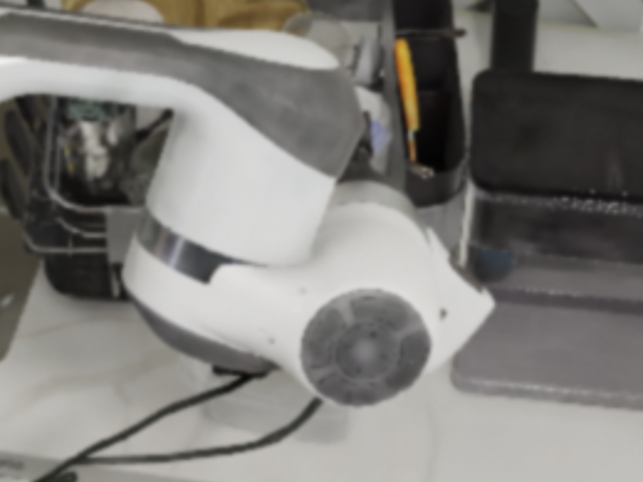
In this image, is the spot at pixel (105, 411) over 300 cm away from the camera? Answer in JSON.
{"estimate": false}
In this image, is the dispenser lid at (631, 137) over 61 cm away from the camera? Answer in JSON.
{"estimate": true}
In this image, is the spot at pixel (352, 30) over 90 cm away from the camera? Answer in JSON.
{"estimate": true}
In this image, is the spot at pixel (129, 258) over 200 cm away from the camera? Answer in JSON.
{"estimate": false}
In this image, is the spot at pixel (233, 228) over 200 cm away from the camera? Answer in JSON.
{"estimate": false}
